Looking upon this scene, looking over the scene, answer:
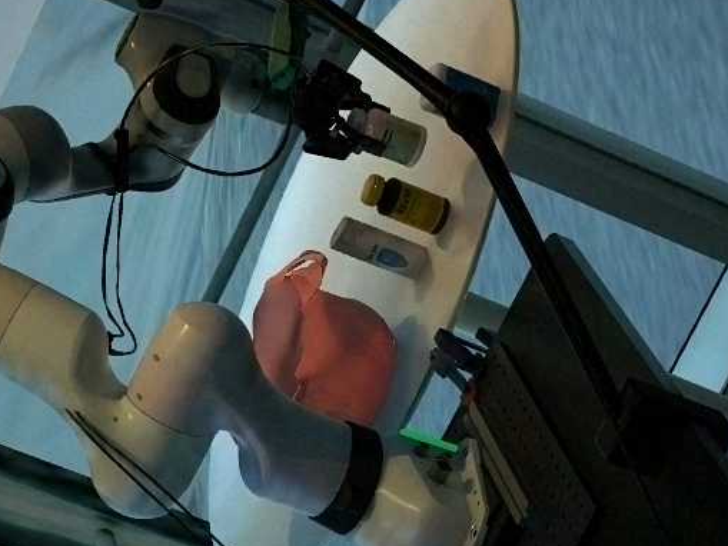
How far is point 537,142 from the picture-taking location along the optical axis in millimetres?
5361

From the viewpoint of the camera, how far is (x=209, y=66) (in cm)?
377.5

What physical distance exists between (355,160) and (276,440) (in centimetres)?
105.7

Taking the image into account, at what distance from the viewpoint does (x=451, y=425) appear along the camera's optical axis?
146.19 inches

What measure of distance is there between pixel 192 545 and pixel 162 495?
79.04 inches

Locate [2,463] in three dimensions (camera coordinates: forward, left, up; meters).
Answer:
(5.299, 0.609, -0.321)

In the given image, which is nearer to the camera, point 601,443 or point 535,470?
point 601,443

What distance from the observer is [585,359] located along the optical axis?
3160 mm

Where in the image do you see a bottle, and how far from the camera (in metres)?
(419, 212), 3.939 metres

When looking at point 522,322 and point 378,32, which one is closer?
point 522,322

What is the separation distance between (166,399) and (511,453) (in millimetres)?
389

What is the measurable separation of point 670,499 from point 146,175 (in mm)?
964

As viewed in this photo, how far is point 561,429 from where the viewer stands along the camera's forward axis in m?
3.414

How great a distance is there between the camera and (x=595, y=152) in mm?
5533

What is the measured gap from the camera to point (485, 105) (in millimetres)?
3198

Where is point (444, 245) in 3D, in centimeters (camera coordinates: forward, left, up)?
(393.3, -10.0, 3.5)

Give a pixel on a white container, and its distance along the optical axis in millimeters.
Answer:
(395,247), 3958 millimeters

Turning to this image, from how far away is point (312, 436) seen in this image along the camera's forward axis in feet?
11.245
